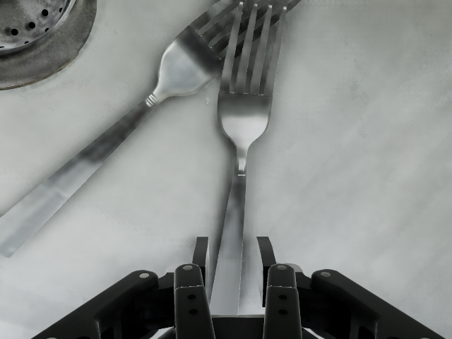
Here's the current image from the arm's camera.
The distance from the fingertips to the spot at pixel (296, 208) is 0.047 meters.
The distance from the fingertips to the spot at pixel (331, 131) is 0.090 meters.
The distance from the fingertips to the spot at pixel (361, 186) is 0.085 meters.
